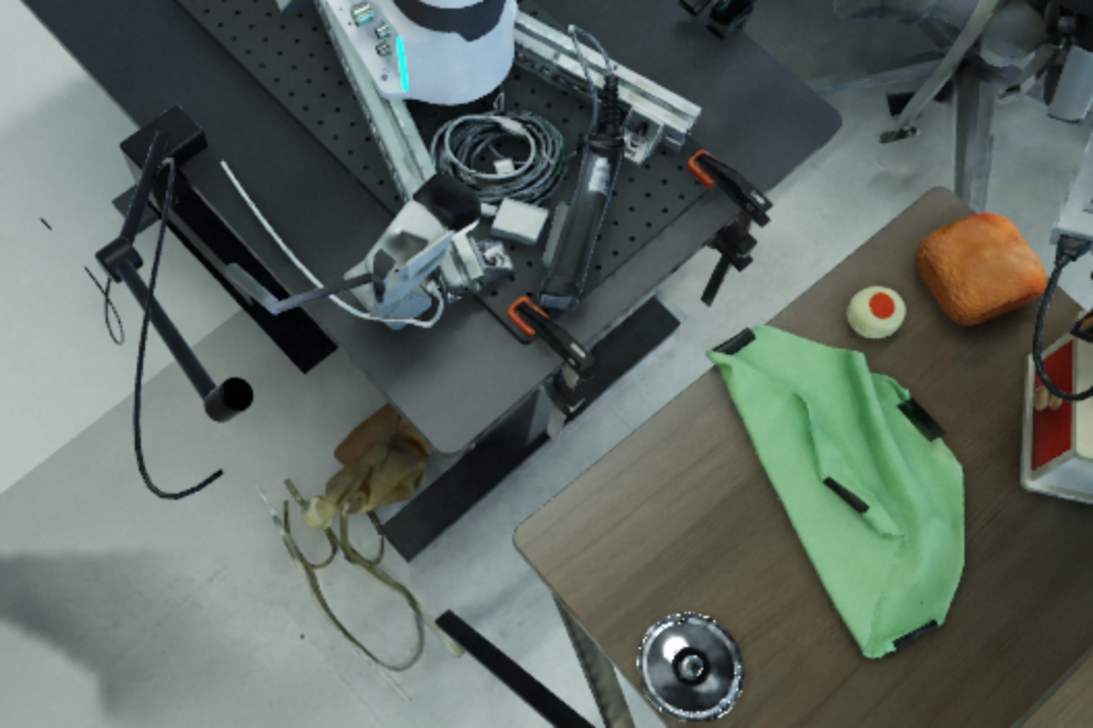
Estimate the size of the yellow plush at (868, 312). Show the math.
Physical size ≈ 5.9 cm
Opposite edges: (846, 312), (905, 312)
Size in the image = 905 - 846 = 59 px
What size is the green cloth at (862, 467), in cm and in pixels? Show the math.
Physical size ≈ 30.8 cm
Opposite edges: (795, 336), (941, 621)
Size in the image = √((941 - 795)² + (621 - 336)²) = 320 px
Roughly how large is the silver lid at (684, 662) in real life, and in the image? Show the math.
Physical size ≈ 10.0 cm
Opposite edges: (651, 628), (731, 709)
Size in the image = √((731 - 651)² + (709 - 628)²) = 114 px
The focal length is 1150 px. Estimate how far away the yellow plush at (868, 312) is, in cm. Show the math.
Distance = focal length × physical size / size in the image = 1150 × 5.9 / 59 = 115.0 cm
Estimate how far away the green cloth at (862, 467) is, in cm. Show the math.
Distance = focal length × physical size / size in the image = 1150 × 30.8 / 320 = 110.7 cm
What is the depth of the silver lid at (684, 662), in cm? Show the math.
Distance = focal length × physical size / size in the image = 1150 × 10.0 / 114 = 100.9 cm
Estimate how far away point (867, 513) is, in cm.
111.0
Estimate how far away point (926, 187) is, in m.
2.10
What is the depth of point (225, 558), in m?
1.81
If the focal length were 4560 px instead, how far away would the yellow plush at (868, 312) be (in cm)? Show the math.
Distance = focal length × physical size / size in the image = 4560 × 5.9 / 59 = 456.0 cm
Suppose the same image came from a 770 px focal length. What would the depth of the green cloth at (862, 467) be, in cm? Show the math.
Distance = focal length × physical size / size in the image = 770 × 30.8 / 320 = 74.1 cm
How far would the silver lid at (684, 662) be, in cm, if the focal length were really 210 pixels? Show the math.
Distance = focal length × physical size / size in the image = 210 × 10.0 / 114 = 18.4 cm
